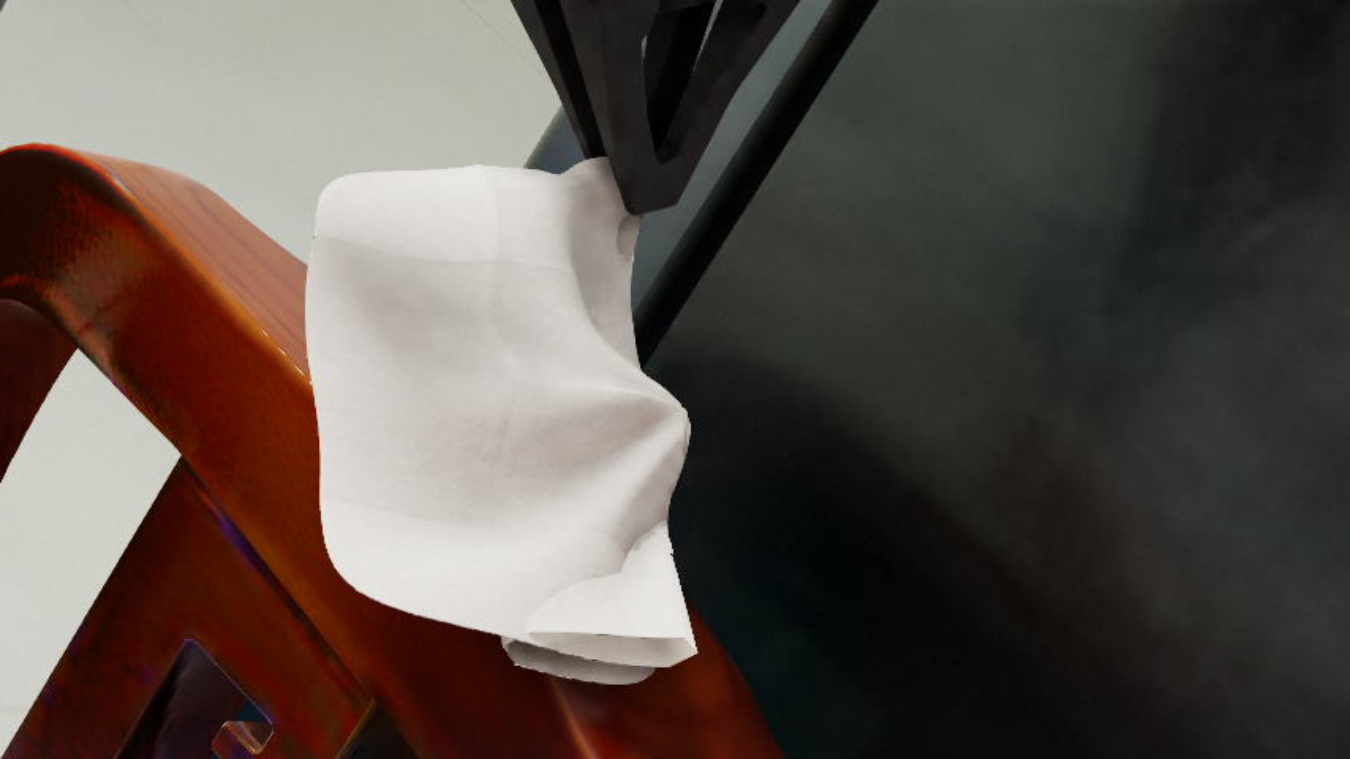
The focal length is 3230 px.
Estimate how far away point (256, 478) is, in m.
0.79
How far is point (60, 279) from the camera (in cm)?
83.9
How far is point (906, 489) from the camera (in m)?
0.89
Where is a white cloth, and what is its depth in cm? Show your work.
Pixel: (451, 373)
Opposite edges: (319, 440), (687, 415)
Size in pixels = √((687 − 319)² + (440 − 415)²) = 369 px
Actual size ≈ 9.0 cm
Depth = focal length × actual size / size in pixels = 3230 × 9.0 / 369 = 78.8 cm
